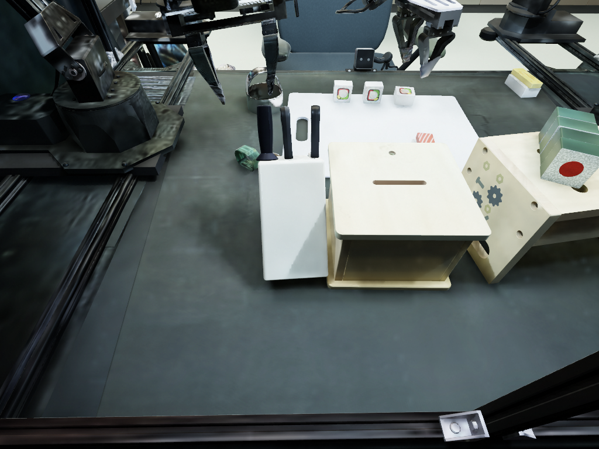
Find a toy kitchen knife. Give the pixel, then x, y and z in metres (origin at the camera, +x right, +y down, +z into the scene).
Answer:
(283,120), at (-0.016, -0.108, 0.328)

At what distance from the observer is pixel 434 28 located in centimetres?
48.8

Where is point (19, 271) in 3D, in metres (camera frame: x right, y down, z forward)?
(-0.355, 0.060, 0.399)

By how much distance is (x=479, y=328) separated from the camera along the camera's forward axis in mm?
354

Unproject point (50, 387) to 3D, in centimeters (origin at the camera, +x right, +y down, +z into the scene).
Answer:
(-24.7, 16.2, 31.2)

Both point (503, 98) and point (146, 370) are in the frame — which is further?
point (503, 98)

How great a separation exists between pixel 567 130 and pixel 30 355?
59.1 centimetres

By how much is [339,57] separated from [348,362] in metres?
1.211

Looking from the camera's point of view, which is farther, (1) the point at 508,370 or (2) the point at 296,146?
(2) the point at 296,146

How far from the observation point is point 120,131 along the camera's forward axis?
47.9 cm

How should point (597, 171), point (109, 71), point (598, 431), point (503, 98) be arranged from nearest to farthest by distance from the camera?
point (598, 431) < point (597, 171) < point (109, 71) < point (503, 98)

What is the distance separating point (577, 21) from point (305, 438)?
1201mm

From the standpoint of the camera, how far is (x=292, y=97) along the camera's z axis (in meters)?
0.675

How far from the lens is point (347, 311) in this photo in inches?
14.40

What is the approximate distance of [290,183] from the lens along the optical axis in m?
0.335

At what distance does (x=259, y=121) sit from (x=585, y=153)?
312mm

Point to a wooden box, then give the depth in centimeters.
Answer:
[413,217], 31.6 centimeters

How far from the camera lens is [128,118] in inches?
18.81

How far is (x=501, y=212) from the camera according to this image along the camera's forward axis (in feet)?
1.166
